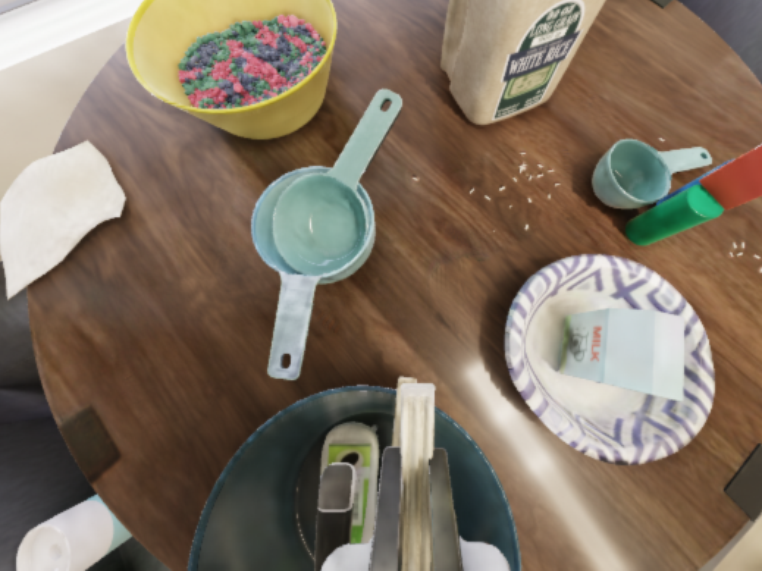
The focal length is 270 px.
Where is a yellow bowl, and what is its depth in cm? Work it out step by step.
Position in the image: (147, 59)
Endpoints: (128, 61), (331, 61)
Span in pixels = 331 − 128 = 203 px
Physical span ≈ 16.8 cm
Distance = focal length × physical span / span in pixels = 270 × 16.8 / 203 = 22.3 cm
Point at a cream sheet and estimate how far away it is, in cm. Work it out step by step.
Position in the image: (63, 213)
Endpoints: (0, 247), (109, 164)
Span in pixels = √((109 − 0)² + (247 − 164)²) = 137 px
Physical span ≈ 12.4 cm
Distance = focal length × physical span / span in pixels = 270 × 12.4 / 137 = 24.4 cm
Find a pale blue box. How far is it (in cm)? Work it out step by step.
Position in the image: (635, 350)
Endpoints: (620, 388), (629, 309)
Span in pixels = √((629 − 620)² + (388 − 309)²) = 80 px
Physical span ≈ 5.1 cm
Distance = focal length × physical span / span in pixels = 270 × 5.1 / 80 = 17.2 cm
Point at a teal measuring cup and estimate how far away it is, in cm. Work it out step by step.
Position in the image: (629, 171)
Endpoints: (651, 147), (651, 202)
Span in pixels = 202 − 147 = 55 px
Physical span ≈ 5.2 cm
Distance = focal length × physical span / span in pixels = 270 × 5.2 / 55 = 25.5 cm
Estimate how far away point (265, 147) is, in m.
0.28
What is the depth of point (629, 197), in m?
0.23
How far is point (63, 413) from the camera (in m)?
0.22
